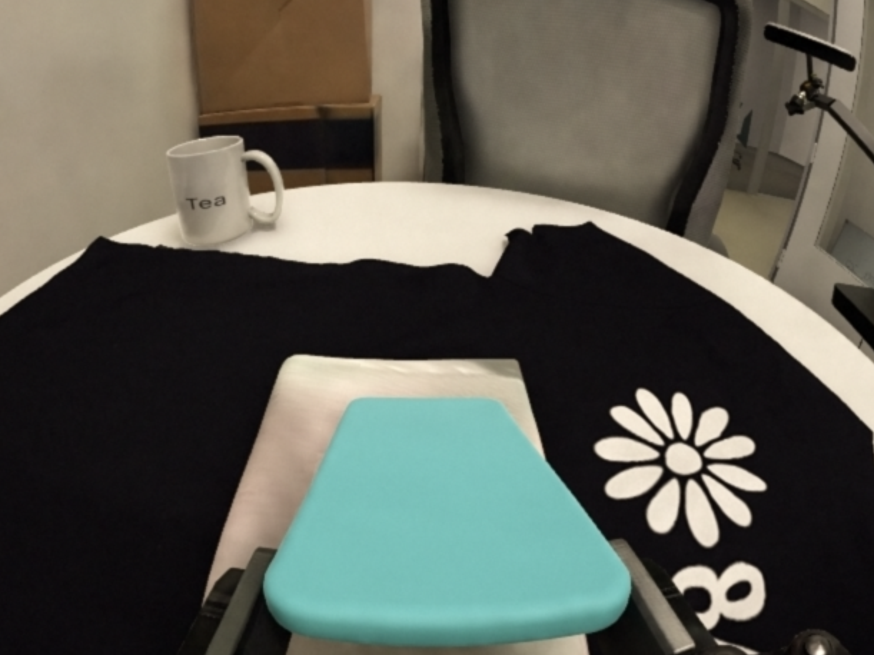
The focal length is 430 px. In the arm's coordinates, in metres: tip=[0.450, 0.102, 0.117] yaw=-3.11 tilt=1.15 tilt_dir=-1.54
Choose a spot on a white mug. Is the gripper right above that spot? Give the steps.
White mug: at (231, 213)
Going straight down, the gripper lands at: (431, 607)
Gap right in the image ≈ -0.188 m
Gap up in the image ≈ 0.332 m
Image right, in the arm's axes = (cos(yaw), sin(yaw)) = (cos(-3.11), sin(-3.11)) = (-1.000, -0.032)
Image up, in the arm's axes = (-sin(yaw), cos(yaw)) = (0.032, -1.000)
Move = gap right × image right + gap up × image up = -0.188 × (-1.000, -0.032) + 0.332 × (0.032, -1.000) = (0.199, -0.326) m
New position = tip + move = (0.450, 0.102) + (0.199, -0.326) = (0.649, -0.224) m
Distance to move = √(0.199² + (-0.326)²) = 0.382 m
Lined up (within 0.02 m)? 0.382 ≥ 0.02, so no
